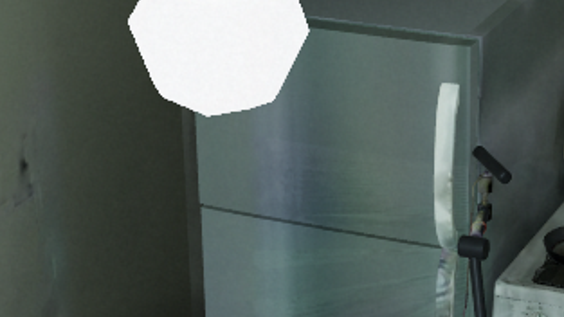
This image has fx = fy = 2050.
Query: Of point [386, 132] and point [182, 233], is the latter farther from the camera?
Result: yes
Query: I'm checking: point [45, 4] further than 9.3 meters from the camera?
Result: no
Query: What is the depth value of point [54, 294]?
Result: Point [54, 294] sits about 5.35 meters away.
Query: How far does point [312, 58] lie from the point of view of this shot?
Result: Depth: 4.74 meters.
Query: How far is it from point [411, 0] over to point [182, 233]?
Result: Best guess: 1.48 meters.
